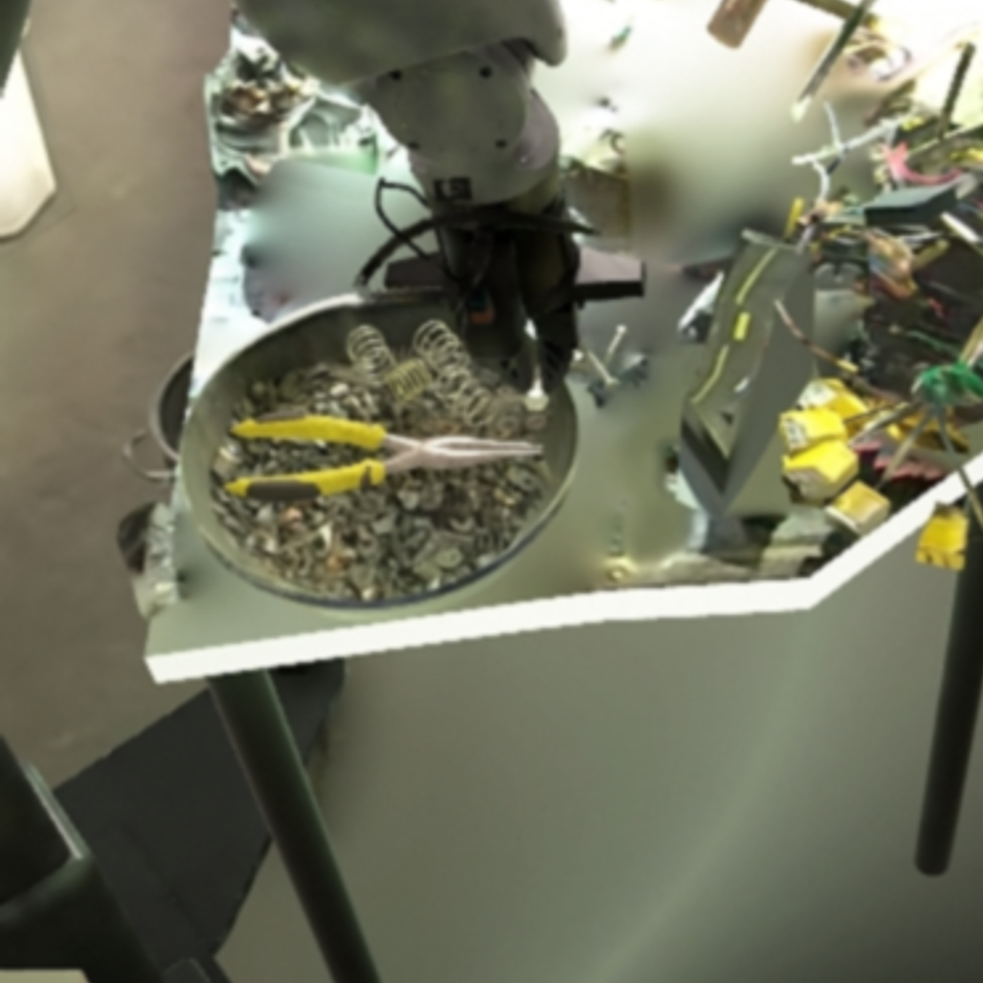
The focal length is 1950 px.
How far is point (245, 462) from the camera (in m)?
1.24
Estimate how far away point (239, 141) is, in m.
1.41
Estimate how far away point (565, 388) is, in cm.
122.1
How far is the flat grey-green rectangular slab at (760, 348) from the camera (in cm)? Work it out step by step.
Actual span ~ 17.5 cm
Endpoints: (709, 513), (792, 245)
Span in pixels = sqrt((792 - 709)**2 + (513 - 245)**2) = 281 px
Depth = focal length * actual span / span in pixels = 1950 * 17.5 / 281 = 121.4 cm
